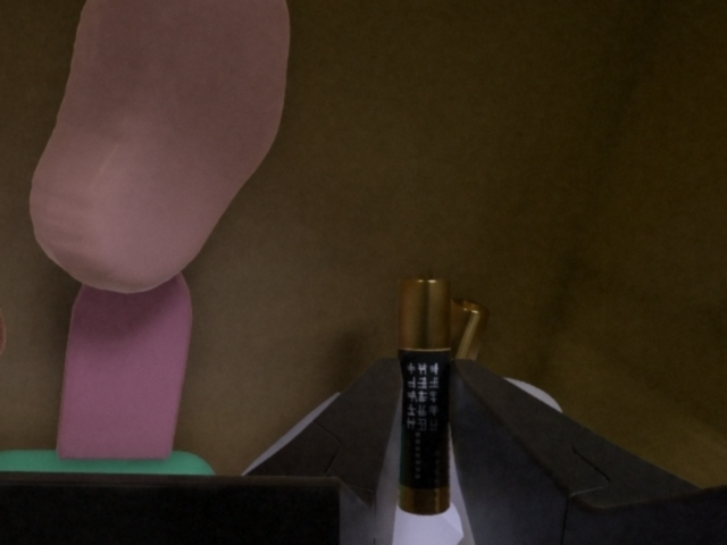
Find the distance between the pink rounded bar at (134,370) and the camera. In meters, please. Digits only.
0.11
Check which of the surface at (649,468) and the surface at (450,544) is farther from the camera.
surface at (450,544)
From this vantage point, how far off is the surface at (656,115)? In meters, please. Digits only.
0.13
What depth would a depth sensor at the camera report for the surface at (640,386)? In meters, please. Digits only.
0.13
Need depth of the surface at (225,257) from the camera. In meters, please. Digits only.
0.12
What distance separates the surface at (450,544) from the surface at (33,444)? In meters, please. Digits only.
0.10
